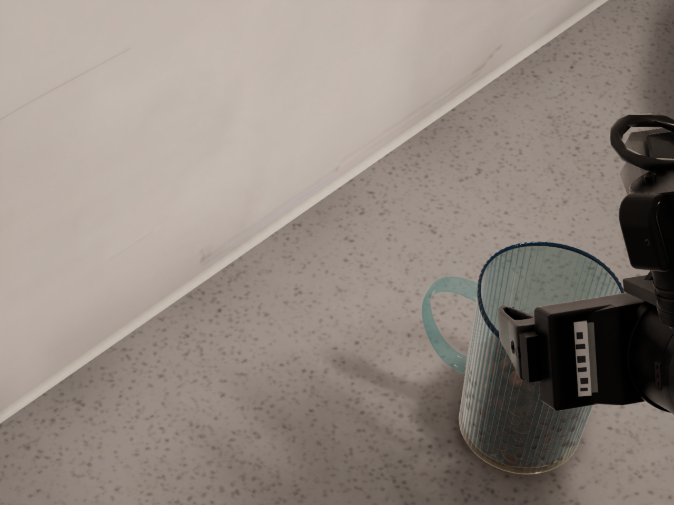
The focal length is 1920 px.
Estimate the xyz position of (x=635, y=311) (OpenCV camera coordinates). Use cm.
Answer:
(13.9, 2.7, 89.3)

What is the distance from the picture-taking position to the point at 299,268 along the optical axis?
1188 millimetres

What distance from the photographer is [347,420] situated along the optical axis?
110.8 cm

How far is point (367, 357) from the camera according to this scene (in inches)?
45.00

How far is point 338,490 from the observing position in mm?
1073

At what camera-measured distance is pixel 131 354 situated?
1128 millimetres

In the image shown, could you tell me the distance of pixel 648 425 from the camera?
112.6 centimetres

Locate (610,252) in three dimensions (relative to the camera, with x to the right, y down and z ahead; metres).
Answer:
(0.174, 0.000, 1.223)

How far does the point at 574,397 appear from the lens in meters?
0.90

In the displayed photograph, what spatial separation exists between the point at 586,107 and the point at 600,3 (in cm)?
11.7

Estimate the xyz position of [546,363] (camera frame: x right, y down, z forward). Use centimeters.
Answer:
(9.8, 5.2, 89.9)

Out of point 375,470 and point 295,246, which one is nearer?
point 375,470

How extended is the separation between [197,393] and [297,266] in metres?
0.12

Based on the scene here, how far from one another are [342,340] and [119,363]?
0.441ft

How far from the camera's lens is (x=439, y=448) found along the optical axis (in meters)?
1.10

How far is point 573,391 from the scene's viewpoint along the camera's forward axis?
0.90 meters

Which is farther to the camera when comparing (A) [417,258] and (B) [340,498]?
(A) [417,258]

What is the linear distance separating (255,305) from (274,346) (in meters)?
0.03

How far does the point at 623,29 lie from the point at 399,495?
1.507 ft

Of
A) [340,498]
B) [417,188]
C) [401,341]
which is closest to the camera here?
[340,498]

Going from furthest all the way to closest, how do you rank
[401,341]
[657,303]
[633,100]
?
[633,100] > [401,341] > [657,303]

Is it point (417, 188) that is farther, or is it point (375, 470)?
point (417, 188)

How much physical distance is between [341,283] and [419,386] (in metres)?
0.09
